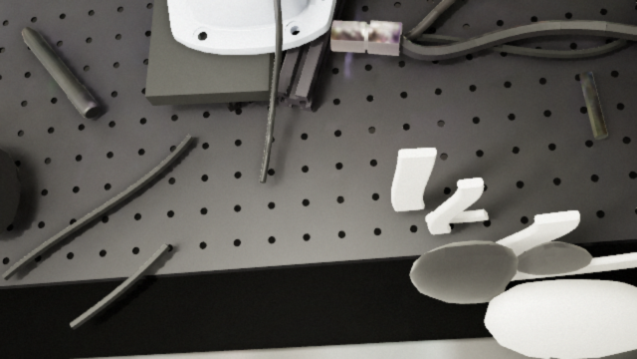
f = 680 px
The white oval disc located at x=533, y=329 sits 424 millimetres from the camera.
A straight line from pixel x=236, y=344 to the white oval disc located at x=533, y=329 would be 250 millimetres long.
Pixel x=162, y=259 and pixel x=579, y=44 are 405 millimetres apart.
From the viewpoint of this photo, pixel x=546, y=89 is 583 millimetres away.
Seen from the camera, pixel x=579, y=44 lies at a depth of 591 millimetres.
